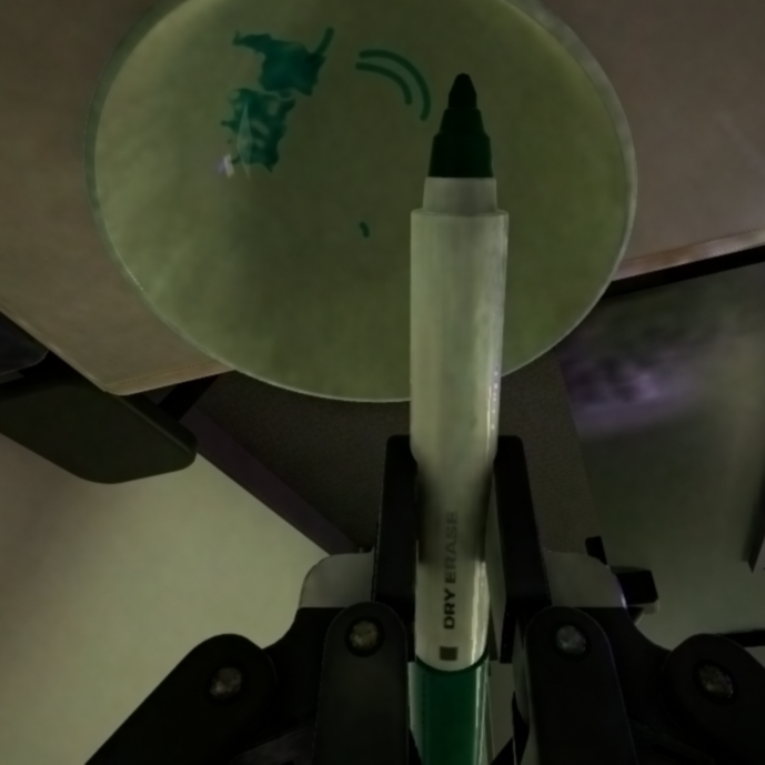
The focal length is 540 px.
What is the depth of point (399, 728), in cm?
6.9
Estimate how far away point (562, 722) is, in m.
0.069
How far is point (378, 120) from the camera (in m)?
0.201
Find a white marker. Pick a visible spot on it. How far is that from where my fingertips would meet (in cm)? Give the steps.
Where the fingertips would meet: pixel (450, 468), depth ≈ 12.2 cm
White marker: pixel (446, 242), depth ≈ 9.1 cm
Forward = object depth − fingertip depth = 9.1 − 12.2 = -3.1 cm
Right of the fingertips ≈ -0.2 cm
Down from the fingertips ≈ -4.5 cm
Distance = √(forward² + right² + down²) = √((-3.1)² + (-0.2)² + (-4.5)²) = 5.5 cm
